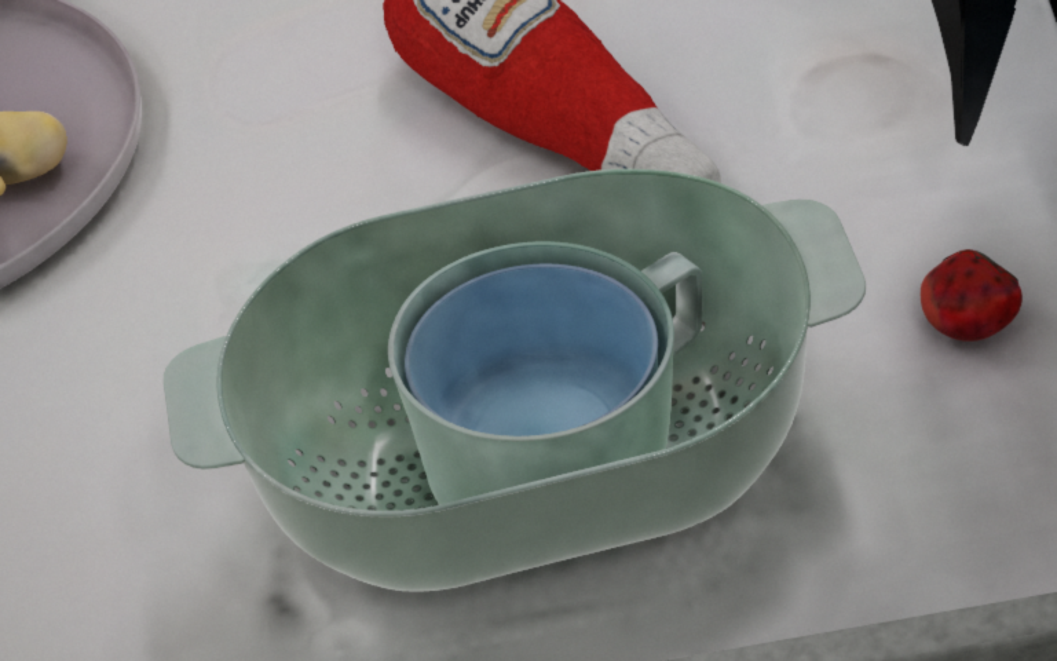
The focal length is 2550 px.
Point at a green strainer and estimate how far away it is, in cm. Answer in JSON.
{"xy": [350, 313], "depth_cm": 120.5}
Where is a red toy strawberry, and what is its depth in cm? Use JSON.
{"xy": [965, 305], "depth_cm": 119.0}
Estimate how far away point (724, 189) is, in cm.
116.6
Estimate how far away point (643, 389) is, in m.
1.095
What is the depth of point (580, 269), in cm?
116.6
